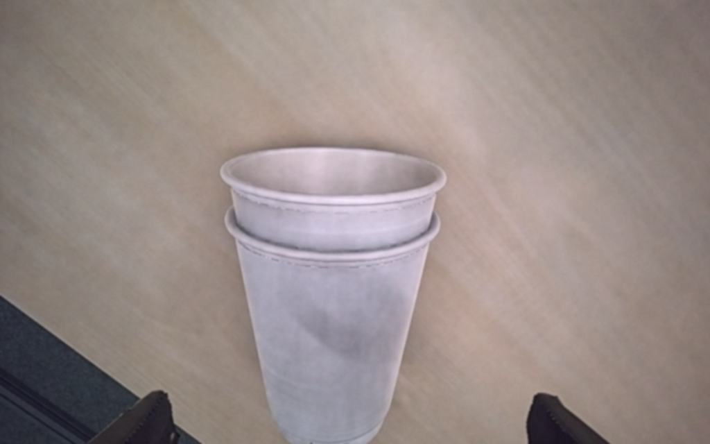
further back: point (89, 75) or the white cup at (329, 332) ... point (89, 75)
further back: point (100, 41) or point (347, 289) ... point (100, 41)
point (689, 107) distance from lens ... 19.6 cm
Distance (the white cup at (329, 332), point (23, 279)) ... 19.1 cm
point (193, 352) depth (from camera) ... 22.0 cm
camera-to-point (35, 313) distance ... 21.2 cm
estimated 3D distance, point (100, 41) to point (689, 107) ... 30.3 cm
